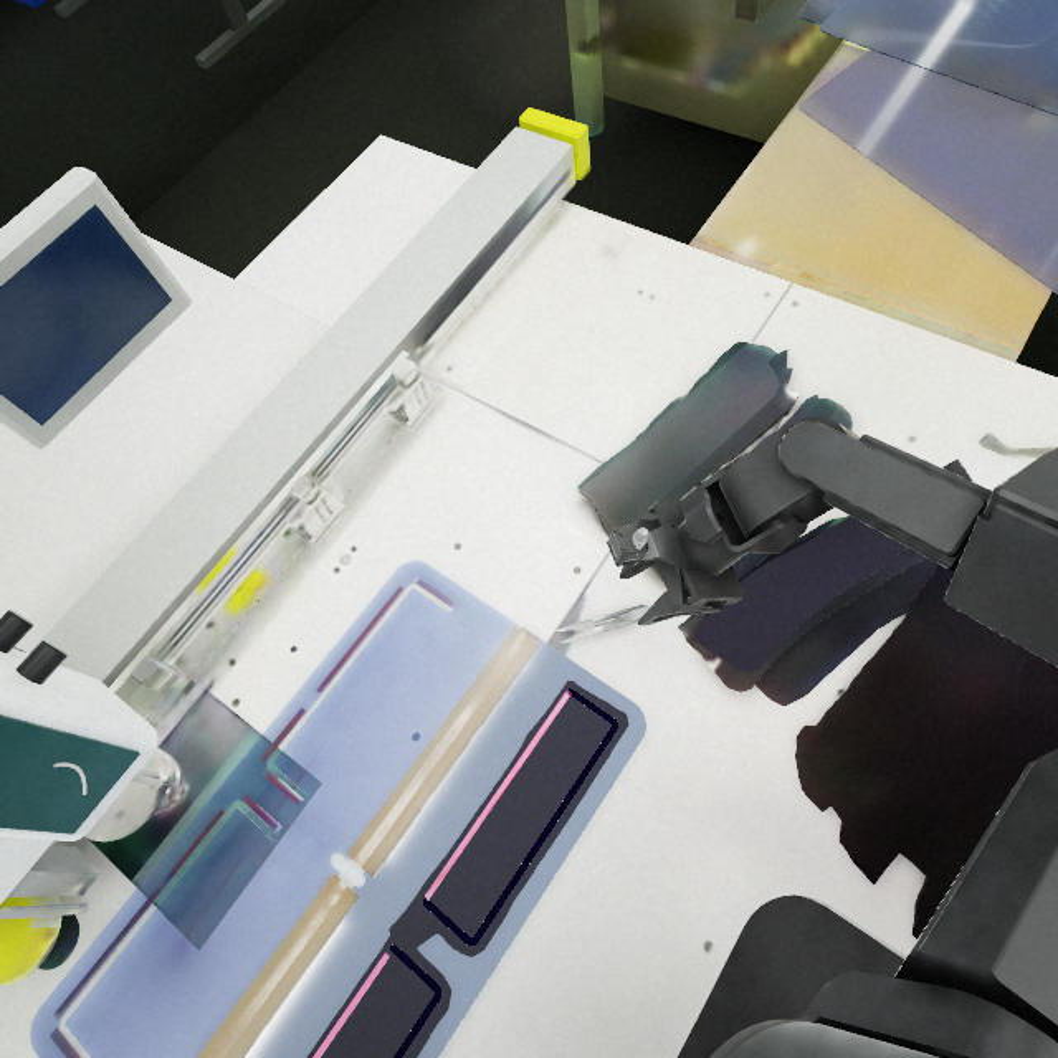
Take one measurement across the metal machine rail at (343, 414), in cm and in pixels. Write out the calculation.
Physical span ≈ 16.1 cm
Opposite edges: (292, 367), (383, 451)
Apparent span = √((383 - 292)² + (451 - 367)²) = 124 px
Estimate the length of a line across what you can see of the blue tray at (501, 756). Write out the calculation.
Physical span ≈ 35.4 cm
Opposite edges: (221, 785), (479, 995)
Apparent span = √((479 - 221)² + (995 - 785)²) = 333 px
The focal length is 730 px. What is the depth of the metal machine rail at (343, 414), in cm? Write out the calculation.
Distance from the camera = focal length · physical span / apparent span = 730 · 16.1 / 124 = 94.8 cm
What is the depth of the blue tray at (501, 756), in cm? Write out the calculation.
Distance from the camera = focal length · physical span / apparent span = 730 · 35.4 / 333 = 77.6 cm
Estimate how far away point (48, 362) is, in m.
0.683
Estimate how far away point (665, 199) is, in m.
2.257
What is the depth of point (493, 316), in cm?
105.9
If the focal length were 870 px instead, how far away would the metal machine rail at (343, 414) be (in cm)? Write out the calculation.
Distance from the camera = focal length · physical span / apparent span = 870 · 16.1 / 124 = 113.0 cm
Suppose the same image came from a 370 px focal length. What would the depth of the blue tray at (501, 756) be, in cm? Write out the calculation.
Distance from the camera = focal length · physical span / apparent span = 370 · 35.4 / 333 = 39.3 cm
